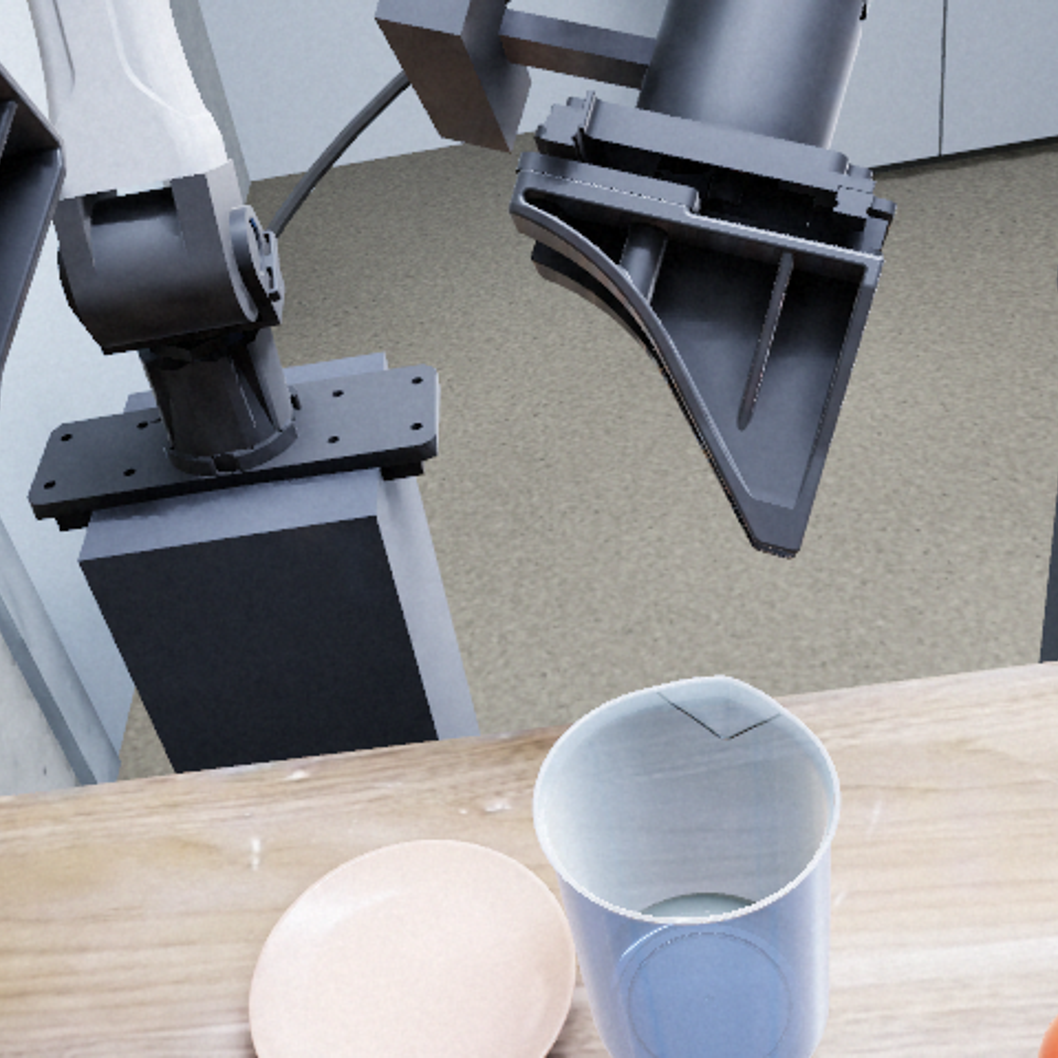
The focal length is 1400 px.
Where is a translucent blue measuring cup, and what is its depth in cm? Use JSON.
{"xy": [679, 966], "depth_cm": 33.7}
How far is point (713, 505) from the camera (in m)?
1.957
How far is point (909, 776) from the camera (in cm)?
46.1
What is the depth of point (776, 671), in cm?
169.2
